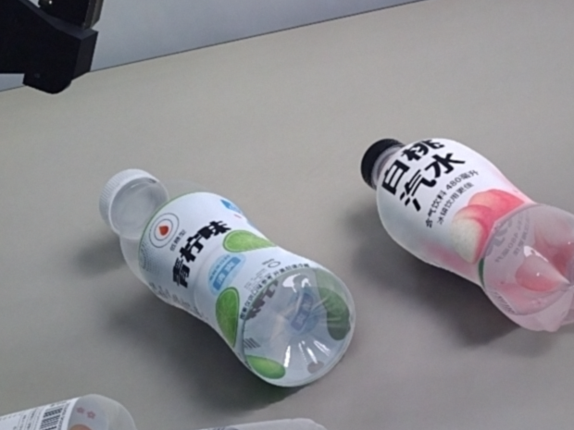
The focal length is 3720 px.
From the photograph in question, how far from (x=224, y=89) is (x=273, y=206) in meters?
0.151

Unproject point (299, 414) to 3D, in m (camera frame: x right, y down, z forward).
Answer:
(0.007, 0.110, 2.040)

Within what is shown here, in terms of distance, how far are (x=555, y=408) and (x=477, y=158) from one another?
0.175 meters

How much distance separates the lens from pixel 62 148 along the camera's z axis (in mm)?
2365

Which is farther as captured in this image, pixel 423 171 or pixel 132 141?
pixel 132 141

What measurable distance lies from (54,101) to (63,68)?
0.735 metres

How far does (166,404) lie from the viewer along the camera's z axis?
6.888ft

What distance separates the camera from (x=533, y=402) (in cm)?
196.3

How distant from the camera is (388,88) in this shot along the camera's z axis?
226.3 centimetres

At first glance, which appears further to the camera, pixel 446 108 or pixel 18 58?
pixel 446 108

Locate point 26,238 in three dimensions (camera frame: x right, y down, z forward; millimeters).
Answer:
(-161, 14, 2299)

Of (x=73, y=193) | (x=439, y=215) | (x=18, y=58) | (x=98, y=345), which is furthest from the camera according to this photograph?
(x=73, y=193)

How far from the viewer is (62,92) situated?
2.419m

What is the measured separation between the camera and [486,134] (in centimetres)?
218.0

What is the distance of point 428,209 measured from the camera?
204.1 cm

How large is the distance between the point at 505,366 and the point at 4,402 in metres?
0.330

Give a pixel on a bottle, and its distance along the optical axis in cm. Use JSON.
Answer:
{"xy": [299, 312], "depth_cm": 203.9}

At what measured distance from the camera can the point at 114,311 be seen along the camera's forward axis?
2.195 m
